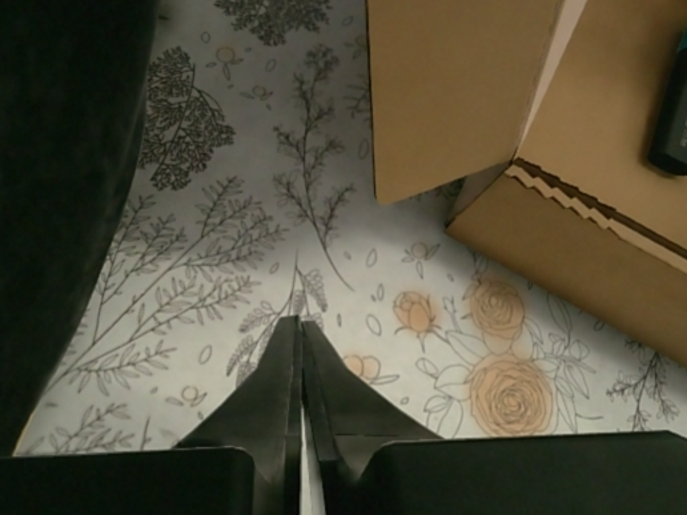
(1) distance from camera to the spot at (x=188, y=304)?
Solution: About 0.237 m.
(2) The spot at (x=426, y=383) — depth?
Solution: About 0.247 m.
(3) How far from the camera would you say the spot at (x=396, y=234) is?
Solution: About 0.268 m.
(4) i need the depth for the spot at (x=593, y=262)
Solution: About 0.238 m.
